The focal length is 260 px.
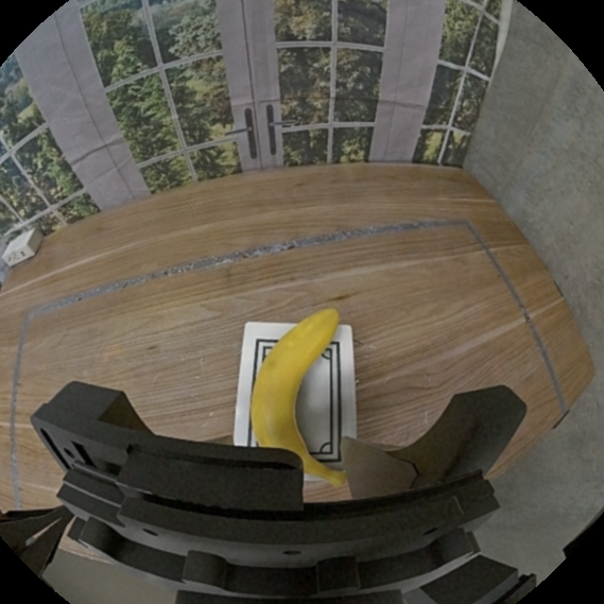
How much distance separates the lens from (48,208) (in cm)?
40.1

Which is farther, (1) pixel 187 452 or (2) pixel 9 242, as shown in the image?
(2) pixel 9 242

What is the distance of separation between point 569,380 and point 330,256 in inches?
22.88

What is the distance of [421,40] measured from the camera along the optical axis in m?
0.321

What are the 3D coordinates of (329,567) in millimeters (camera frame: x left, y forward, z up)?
(-4, 23, -38)

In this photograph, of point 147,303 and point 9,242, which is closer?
point 147,303

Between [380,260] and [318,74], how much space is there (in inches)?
16.15

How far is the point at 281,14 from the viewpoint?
0.842ft

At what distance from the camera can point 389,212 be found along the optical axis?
50.1 cm

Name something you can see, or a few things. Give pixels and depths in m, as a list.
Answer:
- yellow banana [280, 379]: 0.209 m

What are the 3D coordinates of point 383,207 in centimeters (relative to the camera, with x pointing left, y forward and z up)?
(-17.6, 50.9, 20.1)

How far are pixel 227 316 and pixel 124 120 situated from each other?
1.496 feet

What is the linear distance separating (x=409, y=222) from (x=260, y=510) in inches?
21.75

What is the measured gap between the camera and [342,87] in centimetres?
42.2

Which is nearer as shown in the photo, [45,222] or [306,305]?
[306,305]

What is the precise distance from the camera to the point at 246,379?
24.2 cm

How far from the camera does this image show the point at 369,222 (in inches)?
18.93

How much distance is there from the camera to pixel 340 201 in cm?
51.0
